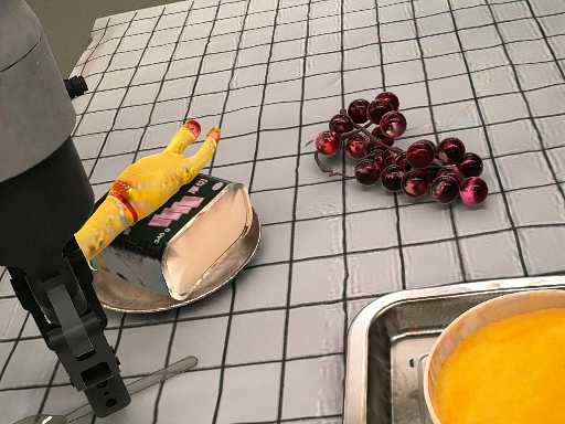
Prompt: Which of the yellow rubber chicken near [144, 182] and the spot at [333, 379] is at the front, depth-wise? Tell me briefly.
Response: The spot at [333, 379].

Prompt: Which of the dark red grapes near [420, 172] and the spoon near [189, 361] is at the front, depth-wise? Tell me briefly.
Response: The spoon.

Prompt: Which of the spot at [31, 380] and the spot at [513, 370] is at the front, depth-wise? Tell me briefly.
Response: The spot at [513, 370].

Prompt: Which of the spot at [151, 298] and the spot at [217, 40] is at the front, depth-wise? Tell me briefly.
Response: The spot at [151, 298].

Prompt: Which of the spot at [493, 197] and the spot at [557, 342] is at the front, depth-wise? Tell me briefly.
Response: The spot at [557, 342].

